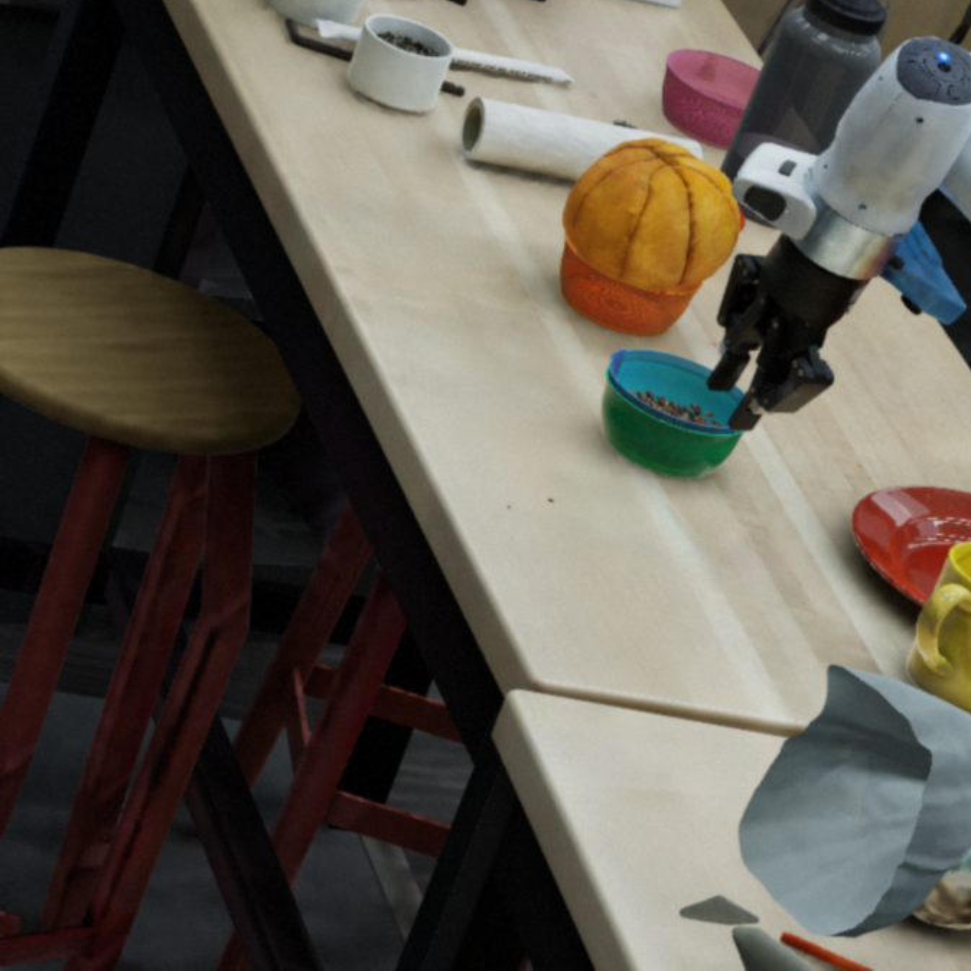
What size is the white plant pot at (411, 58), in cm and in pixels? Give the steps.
Real span ≈ 8.0 cm
Edges: (355, 48), (444, 80)
Apparent span = √((444 − 355)² + (80 − 48)²) = 95 px
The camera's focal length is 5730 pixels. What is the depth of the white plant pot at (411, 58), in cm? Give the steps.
Depth = focal length × real span / apparent span = 5730 × 8.0 / 95 = 482.5 cm
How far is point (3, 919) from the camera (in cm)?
512.7
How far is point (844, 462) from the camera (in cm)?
454.8
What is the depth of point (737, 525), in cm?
436.6
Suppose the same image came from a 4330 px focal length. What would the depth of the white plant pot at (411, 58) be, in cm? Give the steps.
Depth = focal length × real span / apparent span = 4330 × 8.0 / 95 = 364.6 cm
